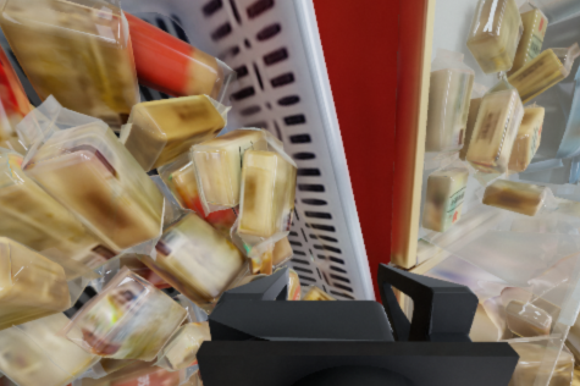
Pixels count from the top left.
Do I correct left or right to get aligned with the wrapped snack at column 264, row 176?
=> Left.
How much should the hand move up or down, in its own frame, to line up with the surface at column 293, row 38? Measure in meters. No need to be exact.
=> Up 0.15 meters.
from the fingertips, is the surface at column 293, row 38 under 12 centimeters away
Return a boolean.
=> False
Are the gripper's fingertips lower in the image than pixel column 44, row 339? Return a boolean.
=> False.
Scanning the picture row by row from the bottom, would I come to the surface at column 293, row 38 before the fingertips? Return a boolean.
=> False.
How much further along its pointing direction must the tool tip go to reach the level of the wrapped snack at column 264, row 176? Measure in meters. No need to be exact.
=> ~0.04 meters.
